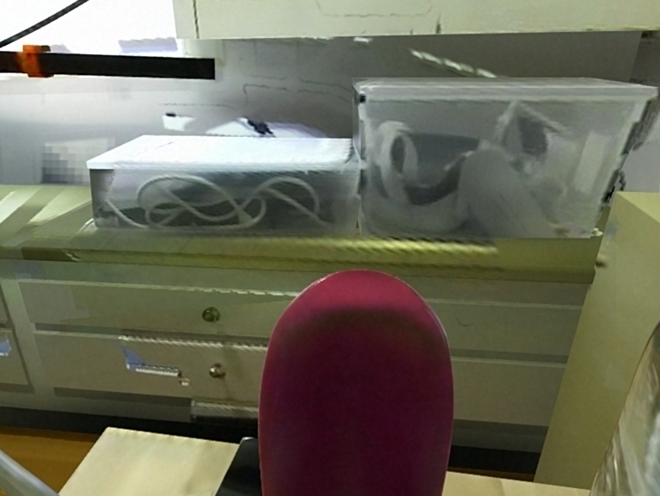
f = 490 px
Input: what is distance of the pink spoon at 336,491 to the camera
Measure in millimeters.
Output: 57 millimeters
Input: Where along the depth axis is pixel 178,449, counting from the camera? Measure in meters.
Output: 0.383 meters
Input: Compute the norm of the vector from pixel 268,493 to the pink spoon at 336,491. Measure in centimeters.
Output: 0.9 centimeters
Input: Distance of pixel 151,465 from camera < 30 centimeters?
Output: no
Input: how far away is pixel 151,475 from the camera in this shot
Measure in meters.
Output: 0.357 meters
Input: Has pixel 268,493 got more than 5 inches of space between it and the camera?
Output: no
